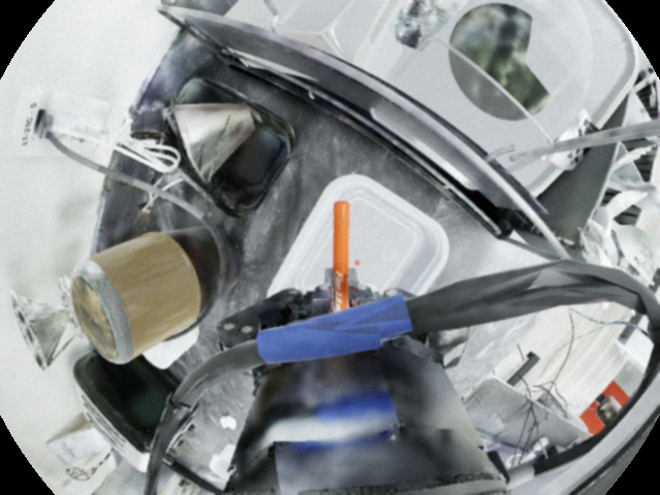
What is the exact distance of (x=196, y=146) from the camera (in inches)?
8.49

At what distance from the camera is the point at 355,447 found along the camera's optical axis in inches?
1.46

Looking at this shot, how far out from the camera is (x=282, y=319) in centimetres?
14.9

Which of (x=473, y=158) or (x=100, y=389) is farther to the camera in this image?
(x=100, y=389)

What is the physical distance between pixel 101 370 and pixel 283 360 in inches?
21.39

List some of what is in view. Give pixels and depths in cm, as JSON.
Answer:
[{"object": "black cord", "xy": [212, 303], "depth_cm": 25.2}]

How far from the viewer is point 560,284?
0.041m

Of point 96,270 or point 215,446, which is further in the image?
point 215,446

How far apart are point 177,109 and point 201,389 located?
0.260 metres

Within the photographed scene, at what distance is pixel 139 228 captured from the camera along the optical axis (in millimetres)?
347

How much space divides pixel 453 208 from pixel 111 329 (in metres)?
0.356

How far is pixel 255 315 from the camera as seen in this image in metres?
0.124

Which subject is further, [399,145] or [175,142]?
[175,142]

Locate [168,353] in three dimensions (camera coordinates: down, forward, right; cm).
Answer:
(15.2, 29.3, -23.2)

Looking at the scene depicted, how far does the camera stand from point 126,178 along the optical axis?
15.6 centimetres

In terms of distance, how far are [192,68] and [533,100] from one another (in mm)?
379

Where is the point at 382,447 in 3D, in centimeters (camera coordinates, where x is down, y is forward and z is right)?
(3.6, 3.6, 0.9)

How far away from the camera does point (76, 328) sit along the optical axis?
207 mm
